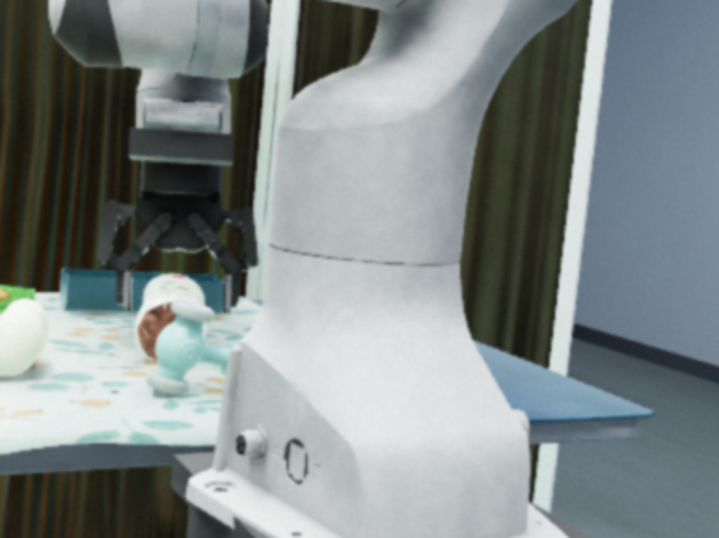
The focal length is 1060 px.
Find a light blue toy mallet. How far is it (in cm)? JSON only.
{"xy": [172, 356], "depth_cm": 82.6}
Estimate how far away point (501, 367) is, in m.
1.113
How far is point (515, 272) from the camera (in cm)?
155.8
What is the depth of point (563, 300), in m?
1.534
